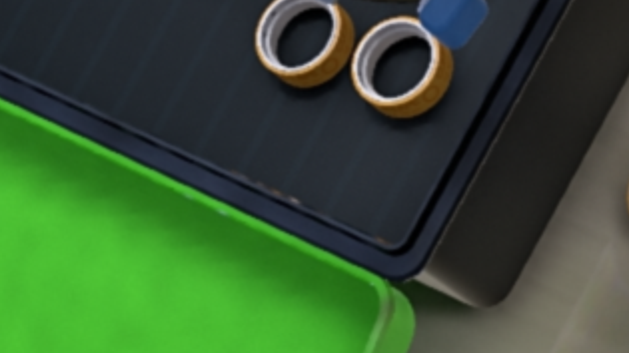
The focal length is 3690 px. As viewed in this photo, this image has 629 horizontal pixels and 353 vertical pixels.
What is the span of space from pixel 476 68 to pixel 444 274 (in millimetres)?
103

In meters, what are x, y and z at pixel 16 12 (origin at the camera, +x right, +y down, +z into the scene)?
(-0.115, -0.064, 1.428)

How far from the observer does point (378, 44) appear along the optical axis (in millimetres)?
1340

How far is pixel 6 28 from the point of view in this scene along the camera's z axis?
142.7 centimetres

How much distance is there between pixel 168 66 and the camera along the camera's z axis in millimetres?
1387

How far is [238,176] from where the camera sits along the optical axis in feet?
4.123

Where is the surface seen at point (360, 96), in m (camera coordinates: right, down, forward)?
(0.017, -0.029, 1.344)

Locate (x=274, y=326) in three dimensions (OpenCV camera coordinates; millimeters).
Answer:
(-14, 52, 1285)

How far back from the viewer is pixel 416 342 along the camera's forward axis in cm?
130.1

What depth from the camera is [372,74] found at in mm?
1345

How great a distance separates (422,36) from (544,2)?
0.111 metres

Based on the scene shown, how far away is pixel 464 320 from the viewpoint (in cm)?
129.6

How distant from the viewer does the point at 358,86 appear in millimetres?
1331

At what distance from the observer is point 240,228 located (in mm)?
1295
